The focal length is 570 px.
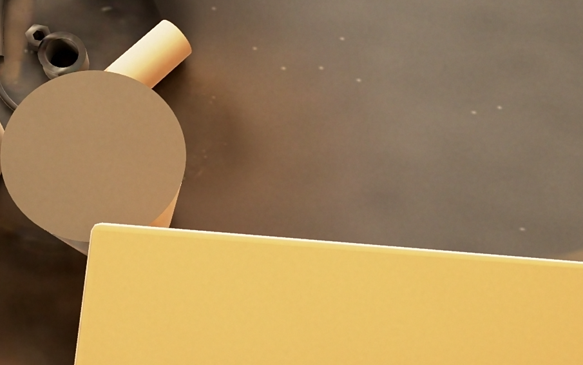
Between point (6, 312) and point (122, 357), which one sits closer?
point (122, 357)

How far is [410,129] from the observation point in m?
0.55

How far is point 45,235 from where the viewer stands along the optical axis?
45.5 cm

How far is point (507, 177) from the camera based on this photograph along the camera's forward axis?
565mm

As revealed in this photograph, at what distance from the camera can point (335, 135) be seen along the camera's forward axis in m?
0.53

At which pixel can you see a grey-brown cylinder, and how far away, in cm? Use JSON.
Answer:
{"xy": [85, 150], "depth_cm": 29.0}

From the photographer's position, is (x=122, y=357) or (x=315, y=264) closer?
(x=122, y=357)

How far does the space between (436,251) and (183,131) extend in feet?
1.08

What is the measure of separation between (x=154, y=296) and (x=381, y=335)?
7.8 centimetres

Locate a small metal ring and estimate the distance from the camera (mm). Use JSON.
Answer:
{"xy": [77, 45], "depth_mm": 465}

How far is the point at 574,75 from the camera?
60.7 cm

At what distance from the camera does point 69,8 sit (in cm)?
49.4

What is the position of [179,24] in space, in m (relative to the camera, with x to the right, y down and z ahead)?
(-0.102, -0.143, 0.515)

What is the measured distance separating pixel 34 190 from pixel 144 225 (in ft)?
0.19

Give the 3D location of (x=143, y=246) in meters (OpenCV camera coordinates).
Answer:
(-0.048, 0.021, 0.185)

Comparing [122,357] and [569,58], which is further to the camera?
[569,58]

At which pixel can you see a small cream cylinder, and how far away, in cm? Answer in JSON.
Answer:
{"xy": [166, 38], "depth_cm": 47.3}

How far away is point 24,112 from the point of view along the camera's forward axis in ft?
0.94

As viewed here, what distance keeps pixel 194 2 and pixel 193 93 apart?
88 millimetres

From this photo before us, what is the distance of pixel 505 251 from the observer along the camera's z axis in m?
0.55
